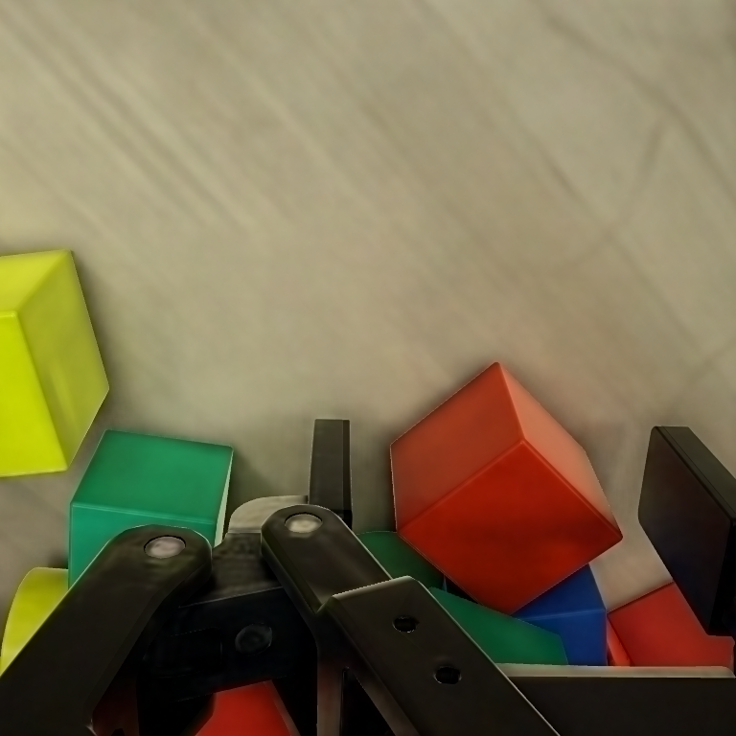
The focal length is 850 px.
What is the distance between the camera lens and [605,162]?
0.151 metres

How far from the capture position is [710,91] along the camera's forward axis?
0.146 meters

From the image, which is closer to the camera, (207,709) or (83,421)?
(207,709)

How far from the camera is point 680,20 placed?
0.460ft

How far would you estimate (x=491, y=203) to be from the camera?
15.4 cm

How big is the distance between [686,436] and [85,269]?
0.116 metres

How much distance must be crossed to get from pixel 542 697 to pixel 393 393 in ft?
0.286

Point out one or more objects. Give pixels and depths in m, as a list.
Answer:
- red cube block [520,488]: 0.147 m

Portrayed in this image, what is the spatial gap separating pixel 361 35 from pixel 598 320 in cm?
7.0

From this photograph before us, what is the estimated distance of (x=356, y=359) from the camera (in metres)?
0.168

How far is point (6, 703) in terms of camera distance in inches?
3.33

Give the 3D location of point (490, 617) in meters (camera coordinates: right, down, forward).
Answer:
(0.023, 0.046, 0.156)

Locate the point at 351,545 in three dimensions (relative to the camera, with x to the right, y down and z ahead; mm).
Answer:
(-2, 24, 113)

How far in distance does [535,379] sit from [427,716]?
0.331ft

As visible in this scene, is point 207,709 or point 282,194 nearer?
point 207,709

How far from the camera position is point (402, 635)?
0.295ft

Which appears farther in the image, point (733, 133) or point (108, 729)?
point (733, 133)

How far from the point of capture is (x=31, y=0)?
137 millimetres
